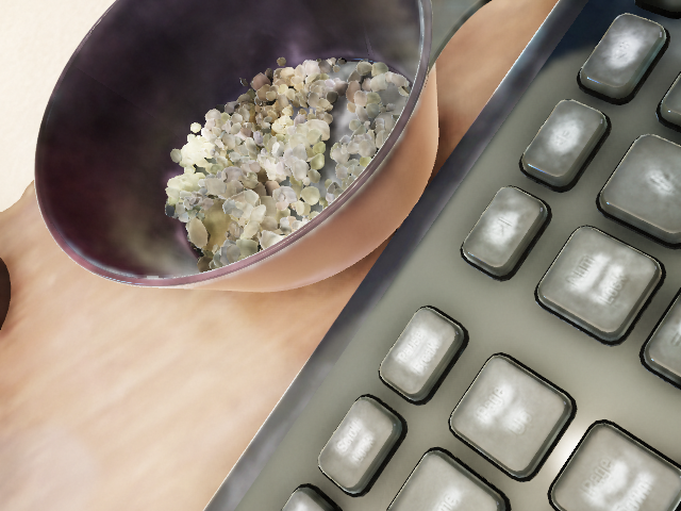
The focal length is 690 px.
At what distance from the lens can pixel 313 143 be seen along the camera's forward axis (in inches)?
6.36

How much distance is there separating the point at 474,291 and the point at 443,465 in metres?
0.030

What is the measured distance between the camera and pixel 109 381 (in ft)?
0.579

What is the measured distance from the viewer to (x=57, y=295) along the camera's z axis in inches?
7.65

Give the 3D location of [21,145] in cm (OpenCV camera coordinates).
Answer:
(-10.3, -3.6, 22.1)

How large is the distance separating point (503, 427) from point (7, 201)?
173mm

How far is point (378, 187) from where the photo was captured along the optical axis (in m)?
0.125

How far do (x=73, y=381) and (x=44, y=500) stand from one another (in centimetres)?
3.0

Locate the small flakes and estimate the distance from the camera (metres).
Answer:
(313, 129), 0.162 metres

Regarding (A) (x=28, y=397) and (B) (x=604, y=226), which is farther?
(A) (x=28, y=397)

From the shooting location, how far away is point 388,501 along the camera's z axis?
0.116 metres

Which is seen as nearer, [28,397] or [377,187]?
[377,187]

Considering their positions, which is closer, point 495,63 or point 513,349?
point 513,349

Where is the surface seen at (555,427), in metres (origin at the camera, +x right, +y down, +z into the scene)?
(0.034, 0.027, 0.107)

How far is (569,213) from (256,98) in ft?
0.302

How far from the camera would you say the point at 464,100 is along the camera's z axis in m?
0.161

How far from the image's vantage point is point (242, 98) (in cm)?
17.9

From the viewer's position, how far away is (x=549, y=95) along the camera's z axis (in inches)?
5.01
